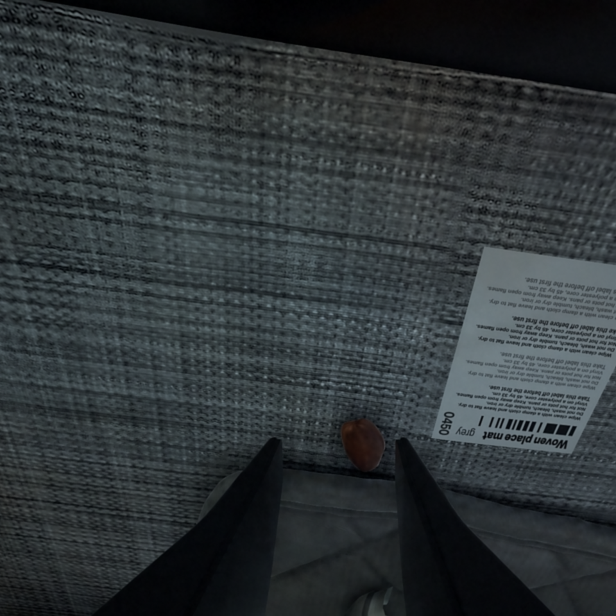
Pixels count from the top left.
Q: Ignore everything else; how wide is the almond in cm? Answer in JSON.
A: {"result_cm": 1.2}
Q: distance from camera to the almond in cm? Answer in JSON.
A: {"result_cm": 9.8}
